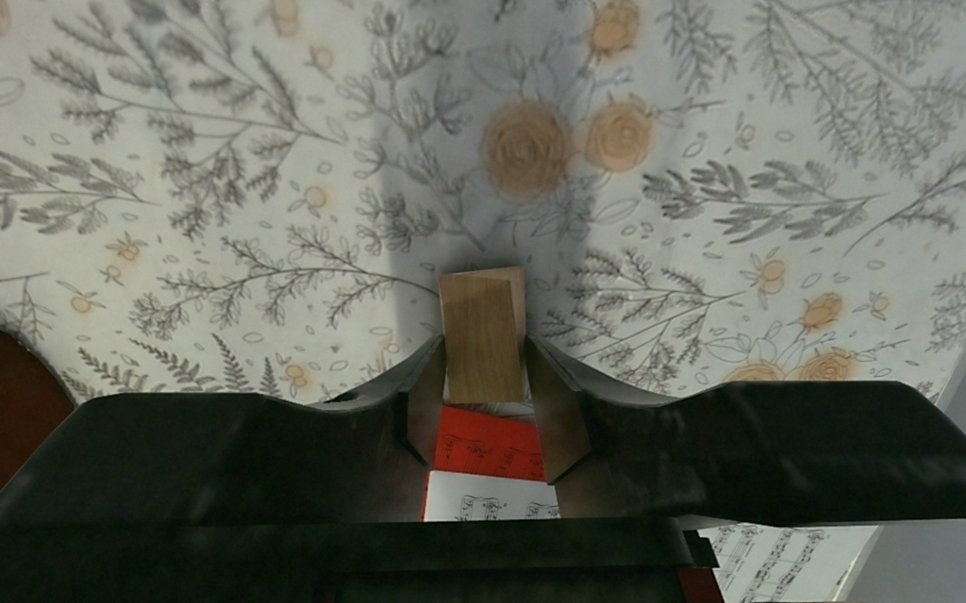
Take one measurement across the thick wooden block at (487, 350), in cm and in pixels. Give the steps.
Physical span ≈ 6.2 cm
Endpoints: (480, 270), (492, 402)
Span in the image = sqrt((492 - 480)^2 + (402 - 270)^2) = 133 px
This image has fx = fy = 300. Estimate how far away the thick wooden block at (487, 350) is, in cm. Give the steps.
Depth = focal length * physical span / span in the image = 300 * 6.2 / 133 = 14.0 cm
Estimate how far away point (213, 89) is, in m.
0.12
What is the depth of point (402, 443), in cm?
8.0
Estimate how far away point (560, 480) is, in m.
0.10
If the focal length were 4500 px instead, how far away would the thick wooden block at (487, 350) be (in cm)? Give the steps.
Depth = focal length * physical span / span in the image = 4500 * 6.2 / 133 = 209.8 cm
